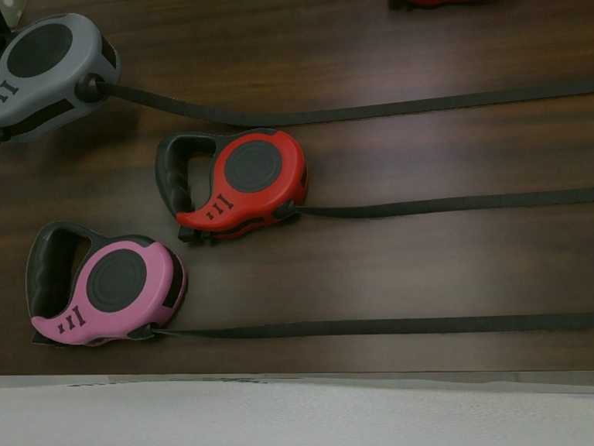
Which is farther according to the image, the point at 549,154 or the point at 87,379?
the point at 87,379

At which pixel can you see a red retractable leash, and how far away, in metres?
(277, 173), 0.294 metres

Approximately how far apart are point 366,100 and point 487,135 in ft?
0.348

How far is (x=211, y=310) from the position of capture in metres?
0.303

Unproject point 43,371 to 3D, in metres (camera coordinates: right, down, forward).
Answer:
(-0.190, 0.112, 0.317)

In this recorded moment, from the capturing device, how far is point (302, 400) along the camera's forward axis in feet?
0.539

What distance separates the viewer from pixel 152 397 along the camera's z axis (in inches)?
6.25

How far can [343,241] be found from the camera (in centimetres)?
29.8

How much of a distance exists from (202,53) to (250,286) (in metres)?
0.248

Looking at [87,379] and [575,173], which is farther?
[87,379]

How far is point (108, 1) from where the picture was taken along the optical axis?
1.540 ft

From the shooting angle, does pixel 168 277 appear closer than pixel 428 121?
Yes

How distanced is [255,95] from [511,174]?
0.763 ft

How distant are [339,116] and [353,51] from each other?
0.075 metres

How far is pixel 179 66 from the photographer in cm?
40.6

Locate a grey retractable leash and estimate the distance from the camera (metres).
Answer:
[49, 51], 0.326 metres

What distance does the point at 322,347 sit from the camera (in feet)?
0.896

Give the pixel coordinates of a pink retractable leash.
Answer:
[110, 282]

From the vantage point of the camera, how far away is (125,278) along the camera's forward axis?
291 mm

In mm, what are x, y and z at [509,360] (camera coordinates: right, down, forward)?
(137, 88, 242)
